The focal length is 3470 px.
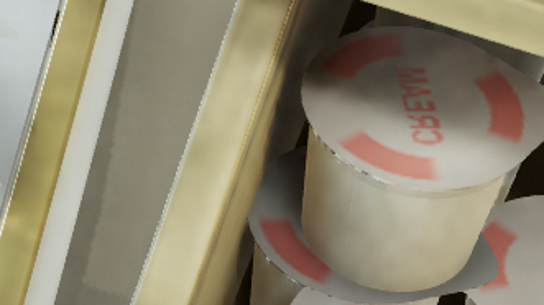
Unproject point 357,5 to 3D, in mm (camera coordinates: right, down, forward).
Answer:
(15, -25, 592)

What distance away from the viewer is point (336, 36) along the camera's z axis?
581 millimetres

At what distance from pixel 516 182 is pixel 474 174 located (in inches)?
3.09

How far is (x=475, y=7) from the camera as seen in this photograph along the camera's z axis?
398 millimetres

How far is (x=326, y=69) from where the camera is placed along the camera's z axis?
500 millimetres

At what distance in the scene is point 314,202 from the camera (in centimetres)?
50.2

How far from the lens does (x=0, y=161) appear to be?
1.562ft

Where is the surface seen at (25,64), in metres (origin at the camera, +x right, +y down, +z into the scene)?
(-0.035, -0.012, 0.491)

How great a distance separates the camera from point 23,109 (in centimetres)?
48.4

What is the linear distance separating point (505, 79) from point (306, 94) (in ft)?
0.100

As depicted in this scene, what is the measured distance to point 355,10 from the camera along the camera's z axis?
0.591 meters

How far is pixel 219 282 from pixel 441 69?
1.76 inches

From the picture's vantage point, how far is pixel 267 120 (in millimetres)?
494

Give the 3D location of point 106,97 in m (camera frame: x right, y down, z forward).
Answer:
(-0.027, -0.009, 0.567)

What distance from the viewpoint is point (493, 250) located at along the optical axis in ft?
1.693
